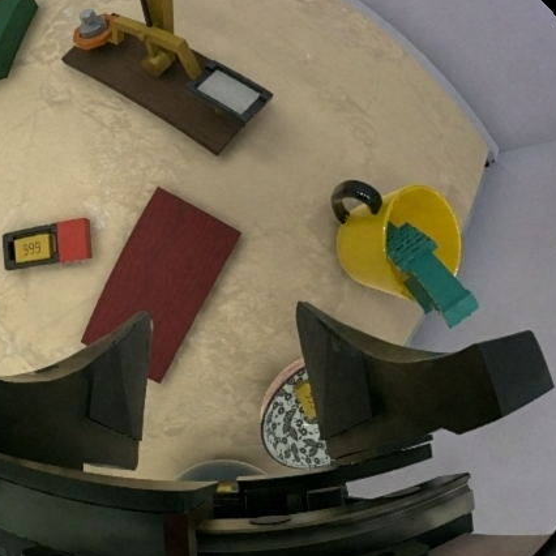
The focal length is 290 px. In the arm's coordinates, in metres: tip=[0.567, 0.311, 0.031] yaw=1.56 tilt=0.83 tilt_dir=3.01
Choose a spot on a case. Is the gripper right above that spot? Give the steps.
Case: at (4, 56)
Spot straight below the gripper: (211, 282)
Offset right in the picture: about -0.223 m
Offset up in the picture: about 0.274 m
Picture right, in the arm's axes = (cos(yaw), sin(yaw)) = (cos(1.56), sin(1.56)) = (0.011, 1.000)
Picture up, in the arm's axes = (-sin(yaw), cos(yaw)) = (-1.000, 0.011)
Move = offset right * picture right + offset up * picture up = -0.223 * (0.011, 1.000) + 0.274 * (-1.000, 0.011) = (-0.276, -0.220) m
New position = tip + move = (0.567, 0.311) + (-0.276, -0.220) = (0.291, 0.091) m
Length of the move = sqrt((-0.276)^2 + (-0.220)^2) = 0.353 m
Lined up (within 0.02 m)? 0.353 >= 0.02, so no
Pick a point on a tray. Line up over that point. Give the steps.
Tray: at (69, 247)
Spot straight below the gripper: (211, 282)
Offset right in the picture: about -0.122 m
Offset up in the picture: about 0.041 m
Picture right, in the arm's axes = (cos(yaw), sin(yaw)) = (cos(1.56), sin(1.56)) = (0.011, 1.000)
Picture up, in the arm's axes = (-sin(yaw), cos(yaw)) = (-1.000, 0.011)
Move = offset right * picture right + offset up * picture up = -0.122 * (0.011, 1.000) + 0.041 * (-1.000, 0.011) = (-0.042, -0.122) m
New position = tip + move = (0.567, 0.311) + (-0.042, -0.122) = (0.525, 0.189) m
Length of the move = sqrt((-0.042)^2 + (-0.122)^2) = 0.129 m
Lined up before moving (within 0.02 m)? 0.129 >= 0.02, so no
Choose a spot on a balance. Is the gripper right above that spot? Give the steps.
Balance: at (154, 82)
Spot straight below the gripper: (211, 282)
Offset right in the picture: about -0.043 m
Offset up in the picture: about 0.191 m
Picture right, in the arm's axes = (cos(yaw), sin(yaw)) = (cos(1.56), sin(1.56)) = (0.011, 1.000)
Picture up, in the arm's axes = (-sin(yaw), cos(yaw)) = (-1.000, 0.011)
Move = offset right * picture right + offset up * picture up = -0.043 * (0.011, 1.000) + 0.191 * (-1.000, 0.011) = (-0.191, -0.041) m
New position = tip + move = (0.567, 0.311) + (-0.191, -0.041) = (0.376, 0.270) m
Length of the move = sqrt((-0.191)^2 + (-0.041)^2) = 0.195 m
Lined up (within 0.02 m)? 0.195 >= 0.02, so no
